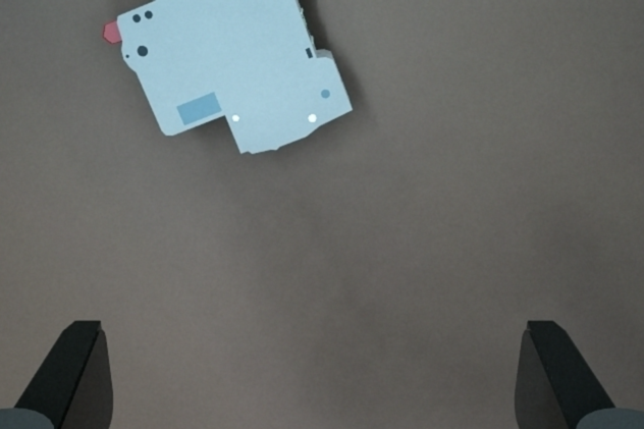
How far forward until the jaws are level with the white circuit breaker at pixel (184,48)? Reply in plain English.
That'd be 6 inches.

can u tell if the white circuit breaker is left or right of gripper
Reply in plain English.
The answer is left.

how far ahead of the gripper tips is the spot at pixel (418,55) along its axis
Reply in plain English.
Something like 7 inches.

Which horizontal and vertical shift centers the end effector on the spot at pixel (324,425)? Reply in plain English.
Translate 0 inches right and 6 inches down.

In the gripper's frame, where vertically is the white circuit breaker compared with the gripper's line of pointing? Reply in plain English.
Target offset 1 inch up.

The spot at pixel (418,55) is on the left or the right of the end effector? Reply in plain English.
From what I can see, right.

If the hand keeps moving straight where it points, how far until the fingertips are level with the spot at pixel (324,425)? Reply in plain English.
Roughly 6 inches ahead of the tips.

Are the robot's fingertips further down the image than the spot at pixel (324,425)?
No.

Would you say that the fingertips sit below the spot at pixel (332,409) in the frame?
No.

